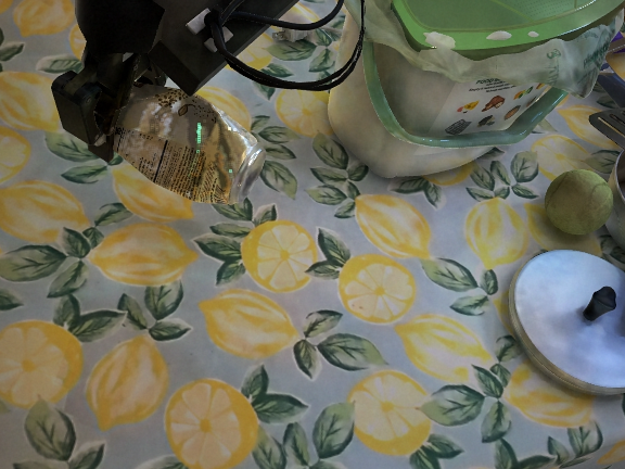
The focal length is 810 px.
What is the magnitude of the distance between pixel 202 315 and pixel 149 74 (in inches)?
8.27

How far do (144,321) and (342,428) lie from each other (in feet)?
0.620

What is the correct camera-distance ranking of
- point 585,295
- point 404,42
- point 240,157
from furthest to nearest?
point 585,295, point 404,42, point 240,157

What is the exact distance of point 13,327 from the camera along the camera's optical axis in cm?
66.1

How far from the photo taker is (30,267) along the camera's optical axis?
27.46 inches

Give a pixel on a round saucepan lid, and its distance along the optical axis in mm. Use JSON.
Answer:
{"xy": [591, 306], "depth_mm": 754}

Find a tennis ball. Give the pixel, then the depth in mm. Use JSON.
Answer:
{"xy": [573, 214], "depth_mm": 818}

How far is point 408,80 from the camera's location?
2.373 ft

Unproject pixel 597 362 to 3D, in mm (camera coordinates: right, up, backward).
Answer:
(258, -115, -743)

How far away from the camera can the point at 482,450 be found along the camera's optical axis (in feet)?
2.270

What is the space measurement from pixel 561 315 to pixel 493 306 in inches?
2.46

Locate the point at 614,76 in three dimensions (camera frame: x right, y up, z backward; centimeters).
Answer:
(36.3, 19.0, -98.8)

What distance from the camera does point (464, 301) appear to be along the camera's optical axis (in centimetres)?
78.1

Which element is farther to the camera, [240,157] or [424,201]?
[424,201]

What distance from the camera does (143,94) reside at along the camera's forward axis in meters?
0.651

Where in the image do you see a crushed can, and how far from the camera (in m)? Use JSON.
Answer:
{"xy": [174, 131], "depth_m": 0.657}

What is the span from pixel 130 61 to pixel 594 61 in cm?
42.0

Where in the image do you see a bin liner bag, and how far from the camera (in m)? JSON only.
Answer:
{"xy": [575, 62], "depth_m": 0.727}

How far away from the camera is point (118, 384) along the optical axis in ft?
2.141

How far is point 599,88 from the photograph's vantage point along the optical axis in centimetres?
102.4

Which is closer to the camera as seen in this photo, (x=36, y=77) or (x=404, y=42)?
(x=404, y=42)
